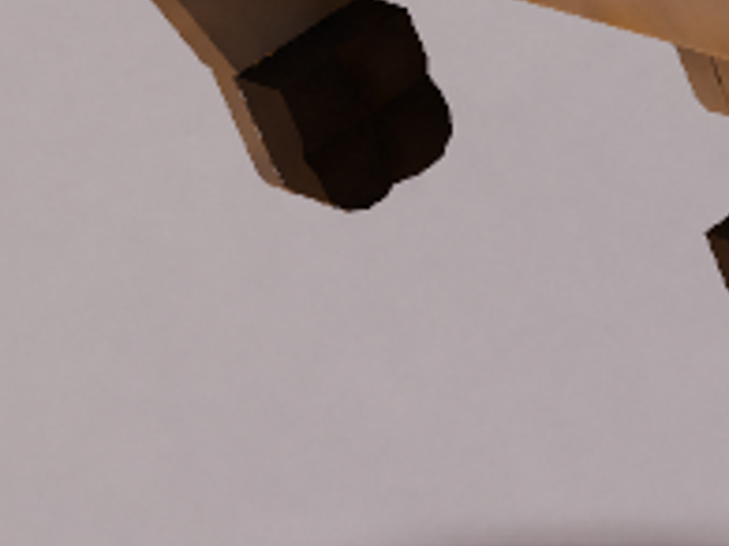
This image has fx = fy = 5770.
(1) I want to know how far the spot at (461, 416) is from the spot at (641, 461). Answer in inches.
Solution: 1.0 inches
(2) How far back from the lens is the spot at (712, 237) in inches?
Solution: 21.6 inches
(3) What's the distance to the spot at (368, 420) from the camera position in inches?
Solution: 30.3 inches
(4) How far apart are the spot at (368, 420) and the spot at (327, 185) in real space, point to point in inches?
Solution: 6.1 inches
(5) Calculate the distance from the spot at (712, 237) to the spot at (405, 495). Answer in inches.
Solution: 8.6 inches
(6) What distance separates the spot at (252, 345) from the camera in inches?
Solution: 30.6 inches
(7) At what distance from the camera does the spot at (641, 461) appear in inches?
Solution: 30.1 inches
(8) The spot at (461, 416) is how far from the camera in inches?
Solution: 30.3 inches
